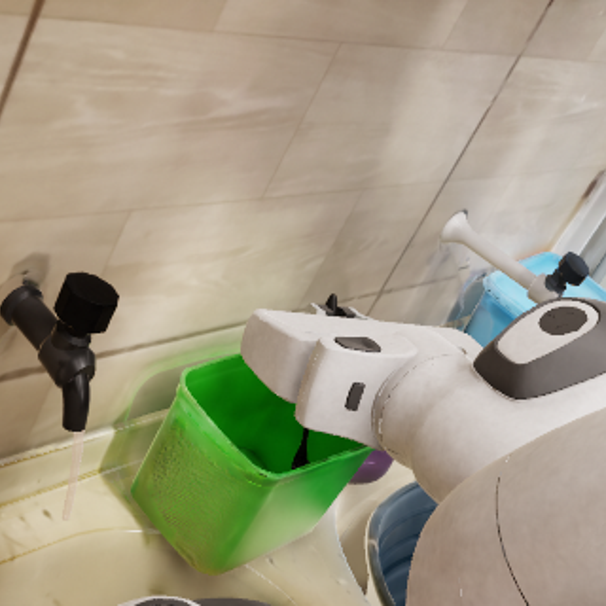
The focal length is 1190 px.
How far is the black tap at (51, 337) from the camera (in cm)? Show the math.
Actual size ≈ 8.7 cm
Edge pixels: (23, 285), (88, 403)
Apparent size = sqrt((88 - 23)^2 + (403 - 285)^2) = 135 px
Distance from the camera = focal length * actual size / apparent size = 1190 * 8.7 / 135 = 76.7 cm
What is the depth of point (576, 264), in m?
1.09
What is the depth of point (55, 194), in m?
0.70
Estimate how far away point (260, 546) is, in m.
0.93
